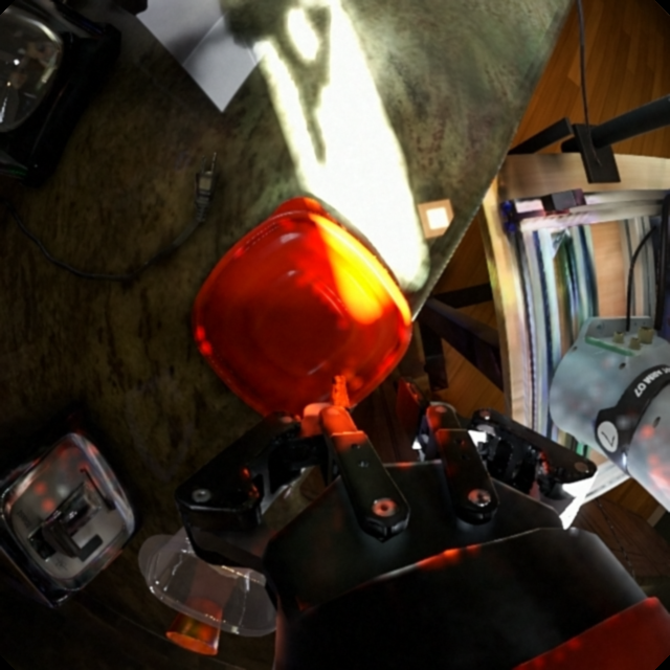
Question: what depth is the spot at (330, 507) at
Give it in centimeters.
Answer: 7.5cm.

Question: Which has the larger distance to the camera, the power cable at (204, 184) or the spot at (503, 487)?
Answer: The power cable at (204, 184).

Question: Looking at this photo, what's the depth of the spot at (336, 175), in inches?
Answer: 8.9in.

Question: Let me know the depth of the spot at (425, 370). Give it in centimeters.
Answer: 116.7cm.

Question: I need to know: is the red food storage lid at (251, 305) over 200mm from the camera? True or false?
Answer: True.

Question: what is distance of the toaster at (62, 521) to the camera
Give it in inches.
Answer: 7.0in.

